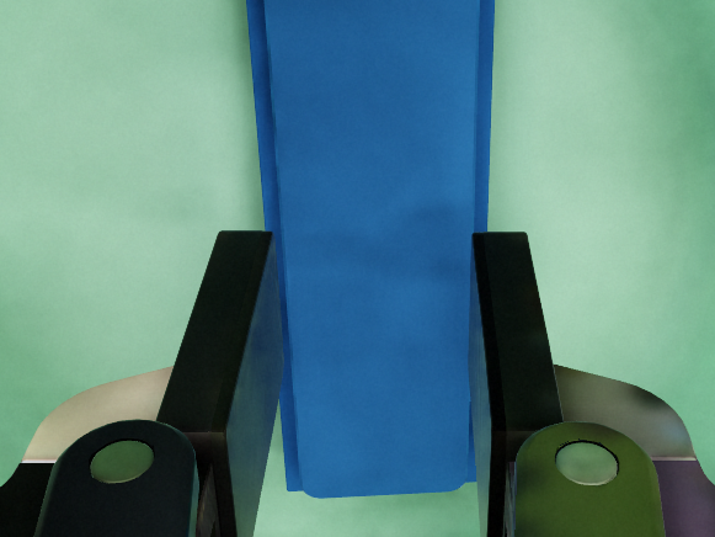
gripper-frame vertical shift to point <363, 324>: Down 0.014 m
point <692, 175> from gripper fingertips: 0.057 m
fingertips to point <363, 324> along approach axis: 0.013 m
